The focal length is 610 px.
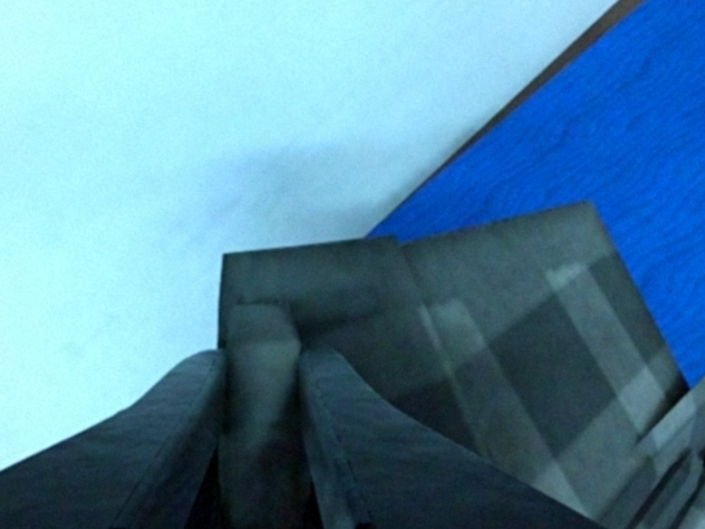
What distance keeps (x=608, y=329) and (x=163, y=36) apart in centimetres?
32.7

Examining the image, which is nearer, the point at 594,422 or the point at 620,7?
the point at 594,422

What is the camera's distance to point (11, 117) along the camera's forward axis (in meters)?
0.348

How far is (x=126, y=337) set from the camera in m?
0.499

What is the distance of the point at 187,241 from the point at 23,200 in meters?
0.130

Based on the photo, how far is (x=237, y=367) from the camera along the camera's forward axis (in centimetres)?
8.7

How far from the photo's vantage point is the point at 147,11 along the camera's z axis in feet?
1.176

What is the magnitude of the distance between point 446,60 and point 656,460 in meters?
0.429

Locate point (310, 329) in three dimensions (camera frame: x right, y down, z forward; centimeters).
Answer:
(-0.8, 1.1, 10.6)

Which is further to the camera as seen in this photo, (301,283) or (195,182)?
(195,182)

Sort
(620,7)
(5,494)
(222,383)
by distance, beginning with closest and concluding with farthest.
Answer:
(5,494) → (222,383) → (620,7)

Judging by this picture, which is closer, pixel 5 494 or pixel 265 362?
pixel 5 494

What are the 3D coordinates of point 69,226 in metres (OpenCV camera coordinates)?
(-0.201, -0.027, 0.410)

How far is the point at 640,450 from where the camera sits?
0.454 feet

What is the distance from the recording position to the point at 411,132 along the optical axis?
543mm

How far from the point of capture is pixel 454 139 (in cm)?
57.8

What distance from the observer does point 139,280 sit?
1.548ft

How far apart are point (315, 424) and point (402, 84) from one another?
471mm

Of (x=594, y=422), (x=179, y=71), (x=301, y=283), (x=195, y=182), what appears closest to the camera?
(x=301, y=283)

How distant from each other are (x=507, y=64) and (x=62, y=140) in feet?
1.250

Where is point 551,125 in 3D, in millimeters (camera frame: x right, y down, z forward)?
(128, -91, 421)

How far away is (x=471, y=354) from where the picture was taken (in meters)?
0.122

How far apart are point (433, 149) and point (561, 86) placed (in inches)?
6.09
